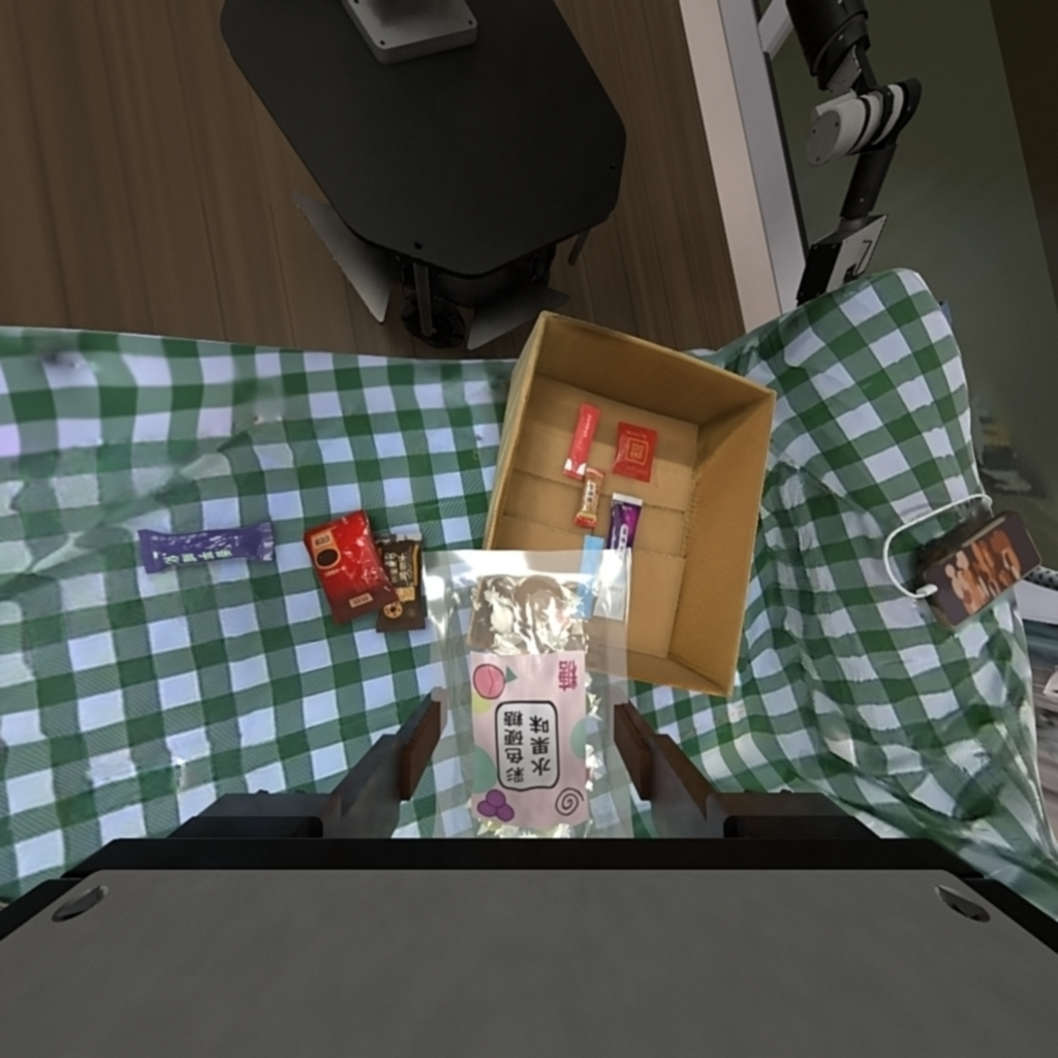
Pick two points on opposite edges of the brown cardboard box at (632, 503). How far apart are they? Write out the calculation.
True size ≈ 27.7 cm
Edges: (494, 479), (757, 525)
Apparent size = sqrt((757 - 494)^2 + (525 - 479)^2) = 267 px
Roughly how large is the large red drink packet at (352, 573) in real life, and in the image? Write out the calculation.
True size ≈ 10.6 cm
Edges: (331, 521), (368, 612)
Apparent size = sqrt((368 - 331)^2 + (612 - 521)^2) = 98 px
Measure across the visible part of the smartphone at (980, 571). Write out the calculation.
True size ≈ 7.1 cm
Edges: (961, 544), (997, 596)
Apparent size = sqrt((997 - 961)^2 + (596 - 544)^2) = 63 px
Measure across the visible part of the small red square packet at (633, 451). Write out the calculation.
True size ≈ 6.9 cm
Edges: (629, 477), (638, 426)
Apparent size = sqrt((638 - 629)^2 + (477 - 426)^2) = 52 px
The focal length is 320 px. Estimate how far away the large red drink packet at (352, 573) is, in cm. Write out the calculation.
Depth = focal length * true size / apparent size = 320 * 10.6 / 98 = 34.6 cm
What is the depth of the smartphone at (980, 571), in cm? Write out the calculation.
Depth = focal length * true size / apparent size = 320 * 7.1 / 63 = 36.1 cm
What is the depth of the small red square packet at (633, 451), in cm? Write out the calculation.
Depth = focal length * true size / apparent size = 320 * 6.9 / 52 = 42.5 cm
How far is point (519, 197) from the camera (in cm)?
50.1
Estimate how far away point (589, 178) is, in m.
0.534
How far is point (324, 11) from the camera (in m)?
0.446
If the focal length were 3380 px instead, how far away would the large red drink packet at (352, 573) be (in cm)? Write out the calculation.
Depth = focal length * true size / apparent size = 3380 * 10.6 / 98 = 365.6 cm
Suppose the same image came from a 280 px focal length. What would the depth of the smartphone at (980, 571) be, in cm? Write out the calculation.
Depth = focal length * true size / apparent size = 280 * 7.1 / 63 = 31.6 cm
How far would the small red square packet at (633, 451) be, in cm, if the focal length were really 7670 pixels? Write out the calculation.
Depth = focal length * true size / apparent size = 7670 * 6.9 / 52 = 1017.8 cm
